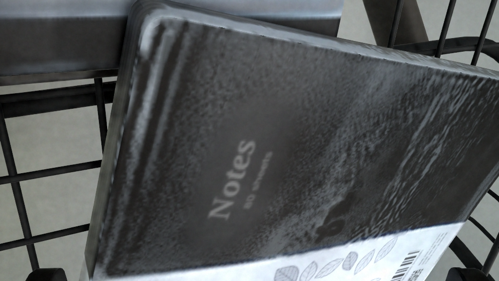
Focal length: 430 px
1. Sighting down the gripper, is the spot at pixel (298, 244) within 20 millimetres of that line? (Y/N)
N
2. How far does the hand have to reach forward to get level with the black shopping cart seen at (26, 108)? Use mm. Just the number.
39
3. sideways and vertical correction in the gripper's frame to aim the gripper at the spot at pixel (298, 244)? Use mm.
right 16; down 32
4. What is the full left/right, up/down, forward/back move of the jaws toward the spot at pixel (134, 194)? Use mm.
left 30; up 15; forward 5
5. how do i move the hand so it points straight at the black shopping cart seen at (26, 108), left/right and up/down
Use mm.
left 71; up 23
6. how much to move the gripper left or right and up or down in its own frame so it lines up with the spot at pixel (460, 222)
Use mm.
right 113; down 75
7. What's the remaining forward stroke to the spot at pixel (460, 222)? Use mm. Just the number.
98
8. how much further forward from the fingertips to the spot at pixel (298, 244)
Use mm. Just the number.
37
